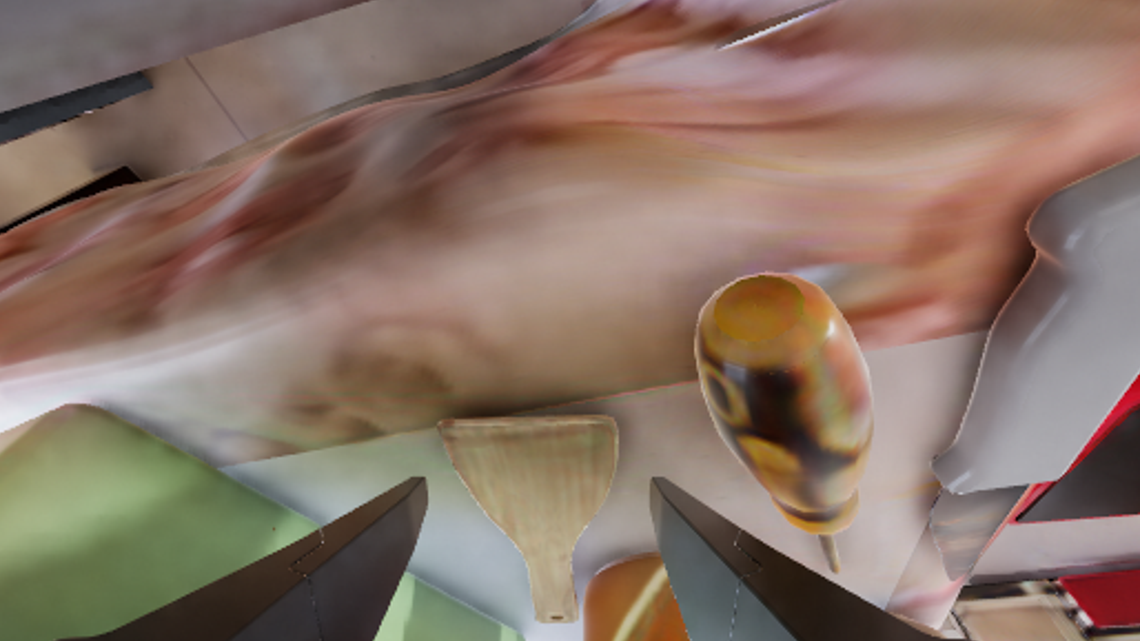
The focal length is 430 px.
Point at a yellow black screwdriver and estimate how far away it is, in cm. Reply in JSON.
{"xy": [781, 342], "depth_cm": 7.4}
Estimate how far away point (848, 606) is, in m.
0.07
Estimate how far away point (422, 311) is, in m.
0.11
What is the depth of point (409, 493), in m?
0.12
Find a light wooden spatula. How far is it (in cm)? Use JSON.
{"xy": [560, 458], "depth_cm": 13.8}
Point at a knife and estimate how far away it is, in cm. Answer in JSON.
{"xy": [1043, 342], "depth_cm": 9.7}
